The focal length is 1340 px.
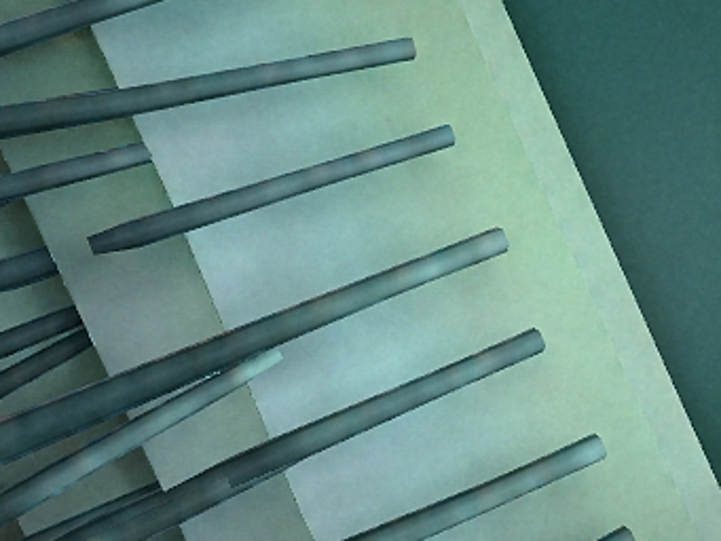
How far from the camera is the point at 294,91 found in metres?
0.098

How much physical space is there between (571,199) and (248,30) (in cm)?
2.8

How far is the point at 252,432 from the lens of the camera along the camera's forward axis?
96 millimetres

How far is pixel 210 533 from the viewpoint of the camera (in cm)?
9.4

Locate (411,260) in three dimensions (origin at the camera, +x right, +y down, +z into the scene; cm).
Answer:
(0.4, -0.1, 9.9)

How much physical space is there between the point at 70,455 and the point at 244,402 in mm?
13

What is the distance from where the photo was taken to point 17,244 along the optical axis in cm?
9.6

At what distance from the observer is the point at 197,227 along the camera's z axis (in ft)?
0.314

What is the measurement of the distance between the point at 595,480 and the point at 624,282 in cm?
1.6

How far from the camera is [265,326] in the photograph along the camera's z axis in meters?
0.095

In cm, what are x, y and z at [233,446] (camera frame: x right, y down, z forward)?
(-0.9, 1.3, 9.5)

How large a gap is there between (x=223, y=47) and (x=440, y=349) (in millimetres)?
27

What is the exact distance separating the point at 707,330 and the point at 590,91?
21mm

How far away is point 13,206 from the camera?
9.6cm

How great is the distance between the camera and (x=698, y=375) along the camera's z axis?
4.12 inches

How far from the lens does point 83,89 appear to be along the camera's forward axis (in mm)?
96

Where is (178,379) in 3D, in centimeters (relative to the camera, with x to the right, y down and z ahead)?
(-1.3, 0.8, 9.3)
